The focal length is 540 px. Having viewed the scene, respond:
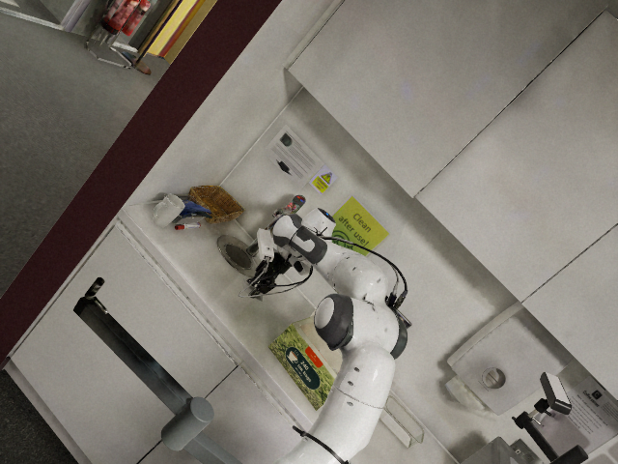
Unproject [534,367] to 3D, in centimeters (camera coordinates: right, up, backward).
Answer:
(75.0, -45.1, -178.6)

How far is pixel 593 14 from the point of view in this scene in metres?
1.43

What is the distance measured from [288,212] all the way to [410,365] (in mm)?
753

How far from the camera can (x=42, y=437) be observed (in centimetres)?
197.3

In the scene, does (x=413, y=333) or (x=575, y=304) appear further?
(x=413, y=333)

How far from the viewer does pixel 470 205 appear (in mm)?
1641

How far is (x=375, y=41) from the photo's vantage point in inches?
65.51

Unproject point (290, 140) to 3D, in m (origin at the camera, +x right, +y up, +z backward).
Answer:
(-0.074, 0.359, -2.111)

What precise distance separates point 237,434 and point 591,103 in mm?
1428

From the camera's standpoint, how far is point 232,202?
222.3cm

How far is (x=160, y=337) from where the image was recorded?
5.676ft

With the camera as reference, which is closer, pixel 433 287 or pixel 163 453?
pixel 163 453

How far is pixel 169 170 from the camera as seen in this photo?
5.844ft

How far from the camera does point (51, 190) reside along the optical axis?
10.063 feet

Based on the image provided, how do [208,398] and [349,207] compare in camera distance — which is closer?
[208,398]

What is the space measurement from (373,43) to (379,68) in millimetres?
80

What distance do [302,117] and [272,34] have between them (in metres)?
0.53
